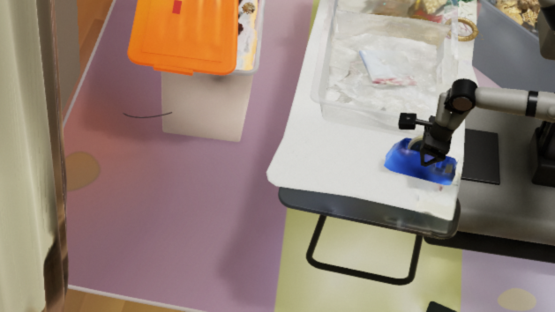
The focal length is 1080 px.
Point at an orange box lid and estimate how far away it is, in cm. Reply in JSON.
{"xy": [203, 39], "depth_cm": 319.9}
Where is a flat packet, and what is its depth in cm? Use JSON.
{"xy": [383, 73], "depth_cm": 303.1}
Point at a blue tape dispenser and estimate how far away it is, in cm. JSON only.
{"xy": [404, 161], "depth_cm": 280.5}
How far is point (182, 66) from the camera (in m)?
3.122
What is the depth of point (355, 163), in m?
2.857
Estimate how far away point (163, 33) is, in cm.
320.9
